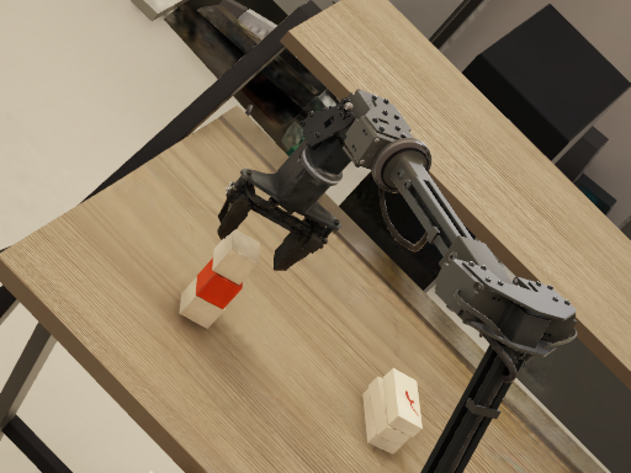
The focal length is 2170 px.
1. Estimate depth: the spot at 296,187.
A: 3.25 m B: 1.83 m C: 5.76 m D: 10.24 m
B: 1.83 m
2. does the red cube at 222,290 exceed 3 m in distance from the camera
A: No B: Yes
A: No
3. Estimate depth: the cream block at 240,248.
A: 1.88 m B: 5.36 m C: 3.17 m
A: 1.88 m
4. Need depth of the spot at 392,79 from the camera.
A: 3.20 m B: 2.15 m
B: 2.15 m
